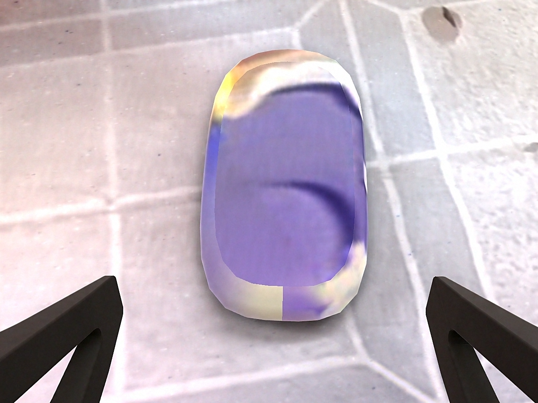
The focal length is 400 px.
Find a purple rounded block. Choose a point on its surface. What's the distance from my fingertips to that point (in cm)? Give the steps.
Where the fingertips would meet: pixel (273, 293), depth: about 11.6 cm
Purple rounded block: pixel (295, 197), depth: about 17.0 cm
Forward = object depth - fingertip depth = 17.0 - 11.6 = 5.4 cm
Right of the fingertips: about 1.0 cm
Down from the fingertips: about -2.8 cm
Distance = sqrt(forward^2 + right^2 + down^2) = sqrt(5.4^2 + 1.0^2 + (-2.8)^2) = 6.2 cm
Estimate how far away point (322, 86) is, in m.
0.186
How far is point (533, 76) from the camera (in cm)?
22.0
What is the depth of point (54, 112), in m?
0.218
